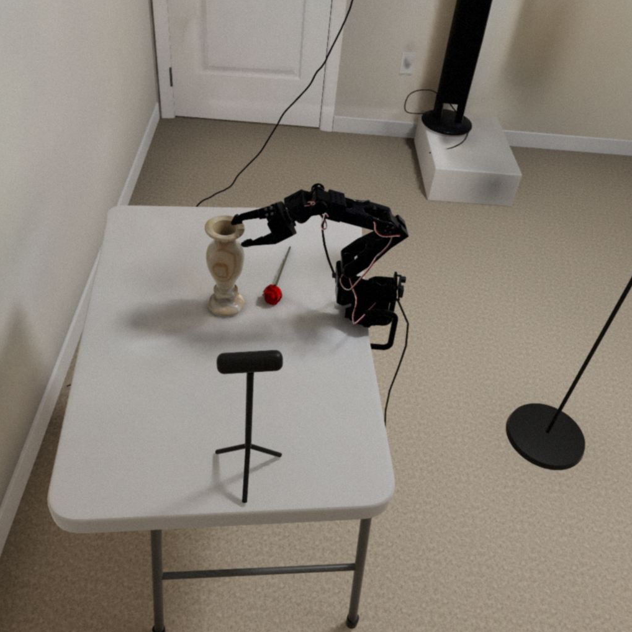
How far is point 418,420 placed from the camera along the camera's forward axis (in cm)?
215.1

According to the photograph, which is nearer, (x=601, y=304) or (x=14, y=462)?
(x=14, y=462)

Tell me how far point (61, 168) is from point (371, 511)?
1.524 m

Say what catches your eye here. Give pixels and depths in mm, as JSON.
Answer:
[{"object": "marble vase", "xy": [223, 260], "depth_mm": 1210}]

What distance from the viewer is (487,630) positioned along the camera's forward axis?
5.500ft

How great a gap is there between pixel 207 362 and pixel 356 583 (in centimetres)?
67.7

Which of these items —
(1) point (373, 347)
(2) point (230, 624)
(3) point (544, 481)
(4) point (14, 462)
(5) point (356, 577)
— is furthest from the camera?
(3) point (544, 481)

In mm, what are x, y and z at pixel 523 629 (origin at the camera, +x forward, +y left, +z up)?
(1686, -540, -816)

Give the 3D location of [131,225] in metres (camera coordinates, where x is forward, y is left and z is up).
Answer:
(1.502, 0.426, 0.211)

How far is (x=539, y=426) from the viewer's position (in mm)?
2149

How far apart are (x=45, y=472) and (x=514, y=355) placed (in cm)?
164.5

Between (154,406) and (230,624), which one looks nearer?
(154,406)

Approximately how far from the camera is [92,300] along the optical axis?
1.310 metres

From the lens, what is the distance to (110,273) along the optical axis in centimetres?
137.4

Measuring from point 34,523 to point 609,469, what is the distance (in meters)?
1.742

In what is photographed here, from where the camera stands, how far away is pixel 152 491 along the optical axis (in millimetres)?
1016

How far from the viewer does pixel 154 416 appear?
111.8 centimetres

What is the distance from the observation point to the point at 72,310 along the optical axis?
2.224m
